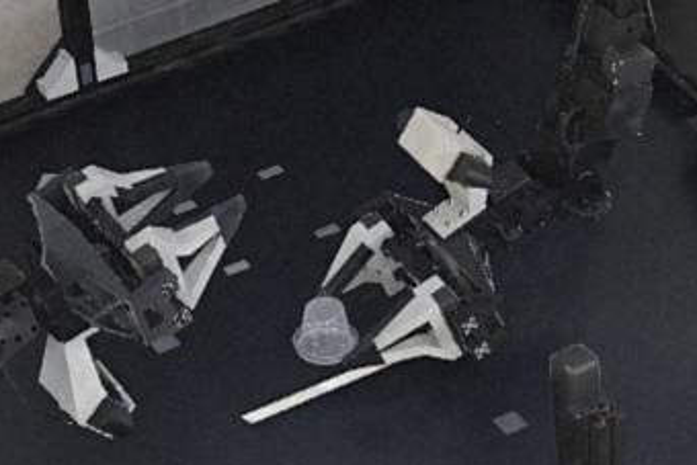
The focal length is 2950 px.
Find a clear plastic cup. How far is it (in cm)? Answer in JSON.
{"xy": [326, 316], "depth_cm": 211.1}
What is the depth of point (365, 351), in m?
2.112
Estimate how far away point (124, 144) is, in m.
2.389
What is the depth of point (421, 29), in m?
2.503
